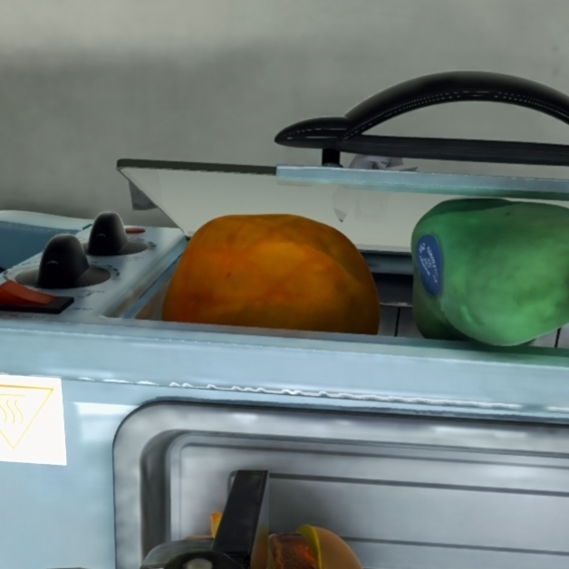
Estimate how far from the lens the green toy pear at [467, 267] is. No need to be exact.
21 centimeters
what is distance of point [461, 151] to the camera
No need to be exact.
23 centimeters
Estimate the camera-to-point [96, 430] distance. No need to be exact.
23 centimeters
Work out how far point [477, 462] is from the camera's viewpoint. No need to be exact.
23 centimeters
